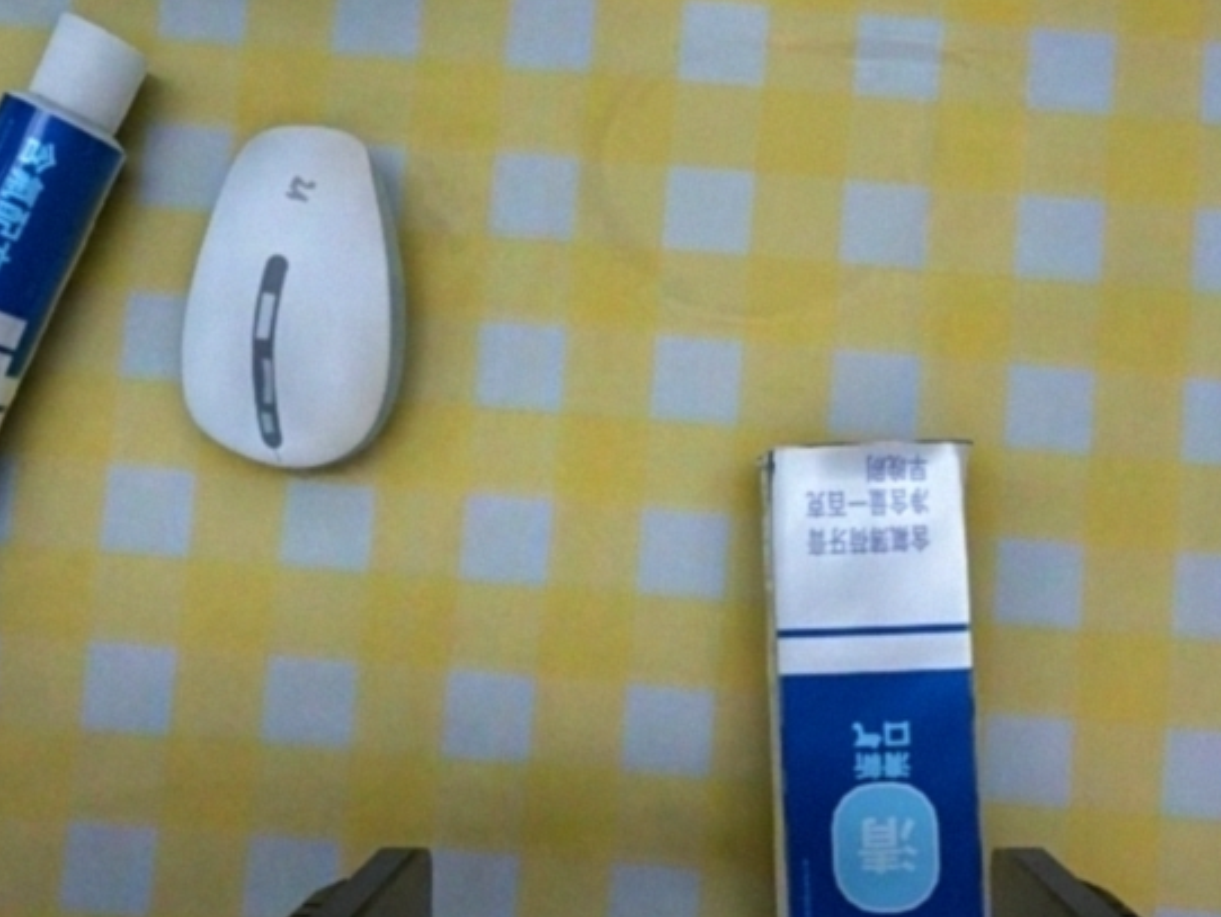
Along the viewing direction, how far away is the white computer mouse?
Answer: Approximately 289 mm.
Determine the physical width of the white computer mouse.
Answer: Approximately 61 mm.
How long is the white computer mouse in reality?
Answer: Approximately 101 mm.
